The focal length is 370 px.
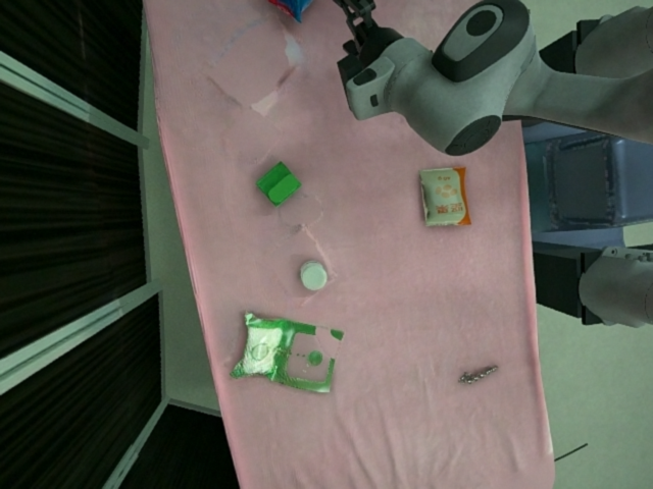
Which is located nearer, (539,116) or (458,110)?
(458,110)

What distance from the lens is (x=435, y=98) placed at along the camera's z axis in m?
0.45

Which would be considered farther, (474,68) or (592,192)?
(592,192)

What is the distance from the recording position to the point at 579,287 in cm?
84.1

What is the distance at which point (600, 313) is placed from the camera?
0.83m

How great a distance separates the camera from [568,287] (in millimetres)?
873

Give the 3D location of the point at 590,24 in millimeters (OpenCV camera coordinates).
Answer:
(561, -468, 780)

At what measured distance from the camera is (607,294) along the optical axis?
0.78 m

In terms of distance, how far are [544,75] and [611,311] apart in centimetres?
57.7

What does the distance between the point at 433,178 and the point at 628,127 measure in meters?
0.38

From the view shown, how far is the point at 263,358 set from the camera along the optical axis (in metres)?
0.74

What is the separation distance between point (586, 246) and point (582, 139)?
467 millimetres

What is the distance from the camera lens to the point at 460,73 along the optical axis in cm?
43.2

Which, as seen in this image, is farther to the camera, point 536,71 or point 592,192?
point 592,192

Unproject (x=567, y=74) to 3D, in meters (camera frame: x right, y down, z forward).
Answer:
(0.314, -0.221, 0.477)

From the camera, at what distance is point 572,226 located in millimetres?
965

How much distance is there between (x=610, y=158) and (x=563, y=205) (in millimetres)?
170

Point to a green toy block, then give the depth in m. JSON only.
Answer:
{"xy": [275, 181], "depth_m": 0.697}
